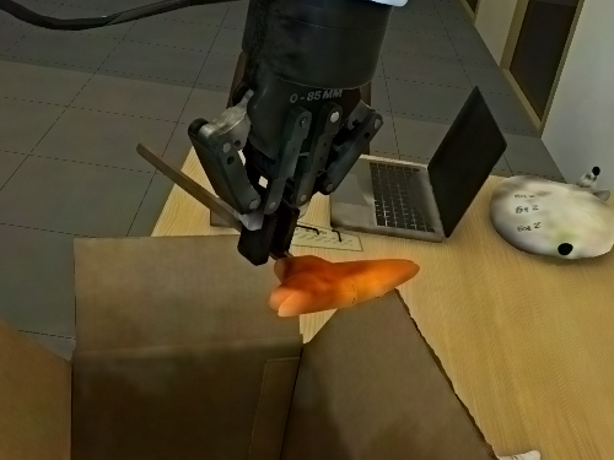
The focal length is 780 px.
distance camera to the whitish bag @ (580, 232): 143.4 centimeters
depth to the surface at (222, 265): 69.6 centimeters
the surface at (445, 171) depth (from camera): 154.2 centimeters
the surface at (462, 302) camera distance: 127.2 centimeters
